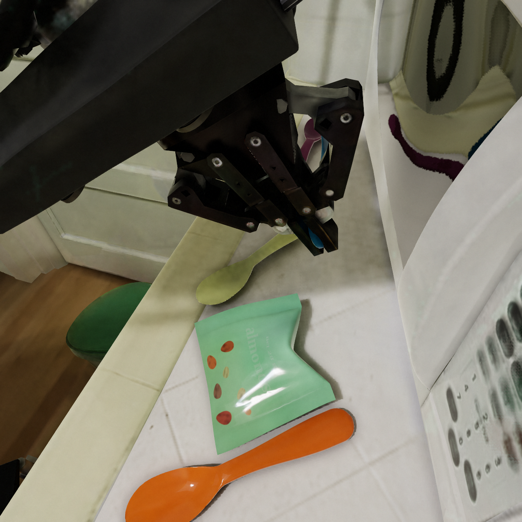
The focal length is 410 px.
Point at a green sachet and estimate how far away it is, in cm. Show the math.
Pixel: (267, 364)
Endpoints: (233, 307), (276, 427)
Apparent size = √((276 - 233)² + (427 - 307)²) = 127 px
True size ≈ 9.7 cm
Depth = focal length × true size / apparent size = 410 × 9.7 / 127 = 31.3 cm
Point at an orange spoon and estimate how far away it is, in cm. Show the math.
Pixel: (337, 427)
Endpoints: (125, 516), (353, 429)
Apparent size = √((353 - 125)² + (516 - 429)²) = 244 px
True size ≈ 15.5 cm
Depth = focal length × true size / apparent size = 410 × 15.5 / 244 = 26.0 cm
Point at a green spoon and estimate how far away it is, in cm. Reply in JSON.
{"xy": [207, 295], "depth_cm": 36.0}
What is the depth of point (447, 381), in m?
0.227
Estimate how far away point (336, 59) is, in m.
0.574
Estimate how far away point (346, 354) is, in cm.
32.5
